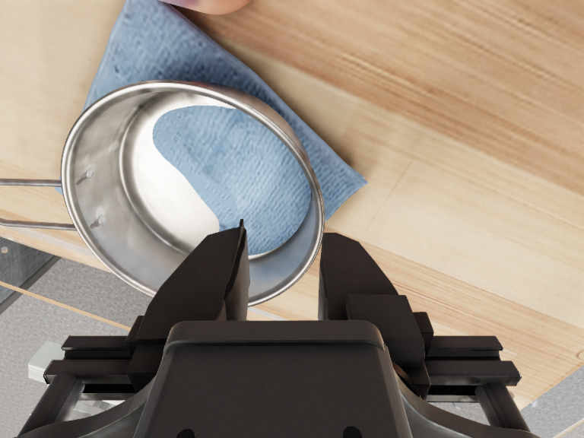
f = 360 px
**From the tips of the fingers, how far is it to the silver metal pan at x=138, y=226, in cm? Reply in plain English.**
Straight-line range from the fingertips to the silver metal pan at x=138, y=226: 8.3 cm.

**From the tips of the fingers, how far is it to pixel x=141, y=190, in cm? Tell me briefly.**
Straight-line range from the fingertips to pixel x=141, y=190: 8.1 cm.

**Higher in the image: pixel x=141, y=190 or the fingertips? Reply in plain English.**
In the image, pixel x=141, y=190 appears higher than the fingertips.

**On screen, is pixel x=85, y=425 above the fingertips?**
No.

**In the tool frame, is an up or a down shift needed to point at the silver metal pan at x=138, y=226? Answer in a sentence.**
For pointing at the silver metal pan at x=138, y=226, the required vertical shift in the gripper's frame is down.

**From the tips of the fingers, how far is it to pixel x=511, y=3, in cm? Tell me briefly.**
Straight-line range from the fingertips to pixel x=511, y=3: 11.2 cm.

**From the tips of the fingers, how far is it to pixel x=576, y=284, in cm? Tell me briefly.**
Straight-line range from the fingertips to pixel x=576, y=284: 15.4 cm.

